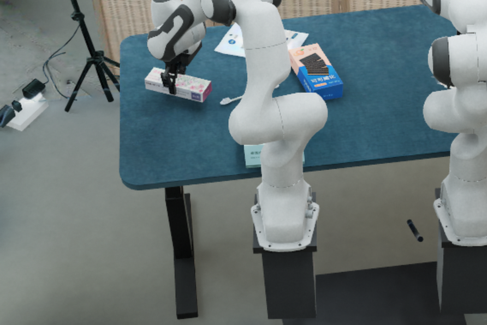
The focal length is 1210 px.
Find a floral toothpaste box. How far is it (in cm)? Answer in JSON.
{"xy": [193, 93], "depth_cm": 363.6}
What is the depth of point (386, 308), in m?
3.774
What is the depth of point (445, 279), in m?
3.393
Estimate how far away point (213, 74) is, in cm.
380.9
